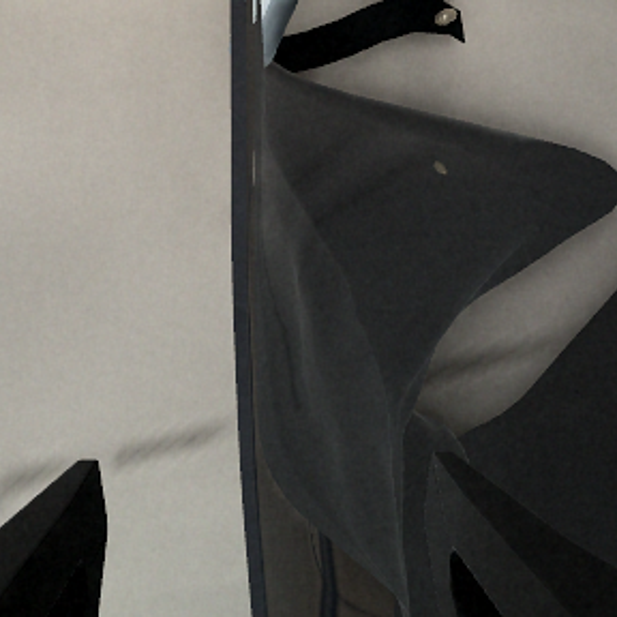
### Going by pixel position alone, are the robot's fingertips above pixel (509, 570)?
yes

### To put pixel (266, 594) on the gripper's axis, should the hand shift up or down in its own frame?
down

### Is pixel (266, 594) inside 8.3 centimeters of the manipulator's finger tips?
yes

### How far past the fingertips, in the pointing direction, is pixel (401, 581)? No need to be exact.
about 5 centimeters

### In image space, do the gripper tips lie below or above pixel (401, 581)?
above

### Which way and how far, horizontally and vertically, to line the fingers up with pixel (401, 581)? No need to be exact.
right 4 centimeters / down 8 centimeters

